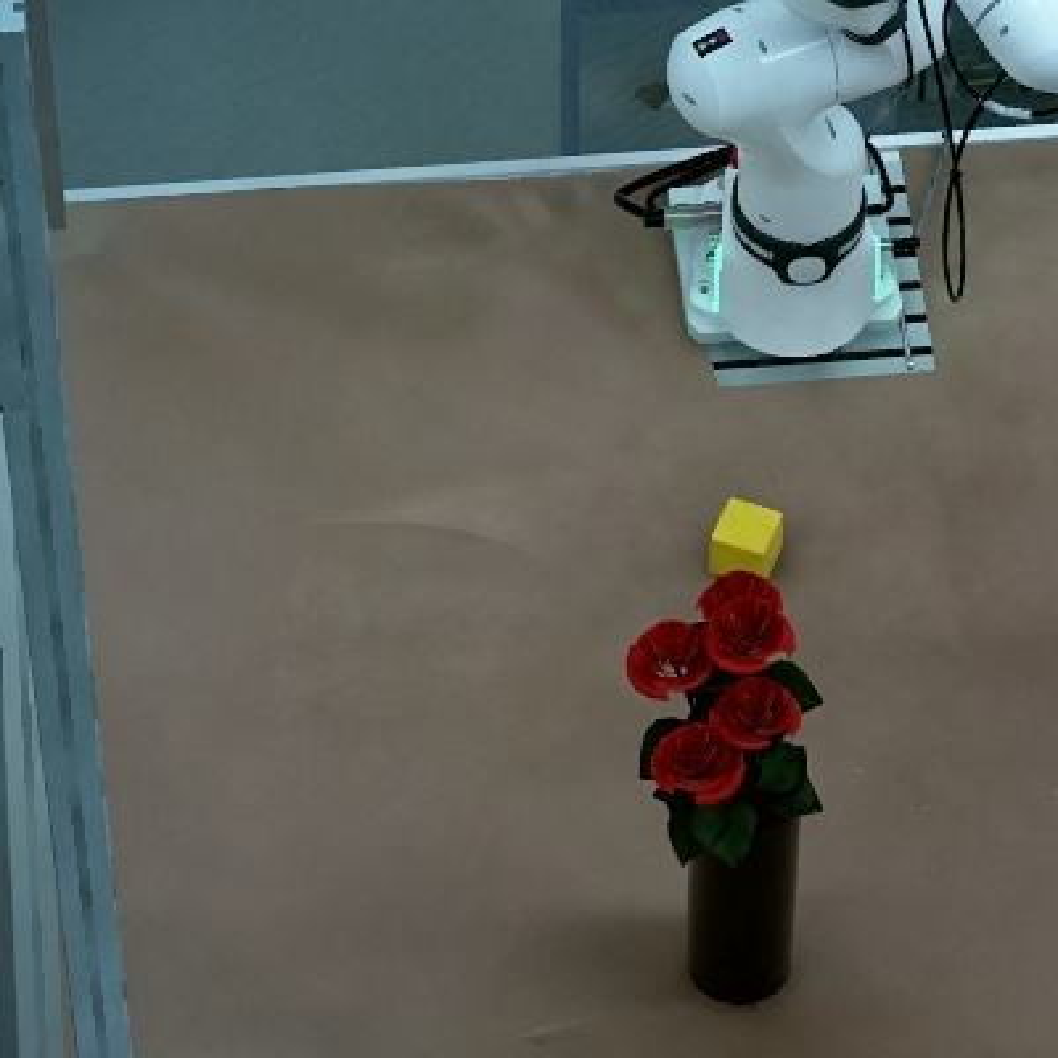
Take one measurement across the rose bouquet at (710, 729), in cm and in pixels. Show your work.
Actual span ≈ 15.1 cm
Edge pixels: (640, 757), (814, 688)
Span in pixels = sqrt((814 - 640)^2 + (757 - 688)^2) = 187 px
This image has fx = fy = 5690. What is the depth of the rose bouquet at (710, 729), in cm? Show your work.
Depth = focal length * actual span / span in pixels = 5690 * 15.1 / 187 = 459.5 cm
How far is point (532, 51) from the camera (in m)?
6.393
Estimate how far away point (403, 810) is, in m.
4.815
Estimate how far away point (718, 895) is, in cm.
458.5
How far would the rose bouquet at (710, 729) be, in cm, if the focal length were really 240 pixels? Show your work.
Depth = focal length * actual span / span in pixels = 240 * 15.1 / 187 = 19.4 cm
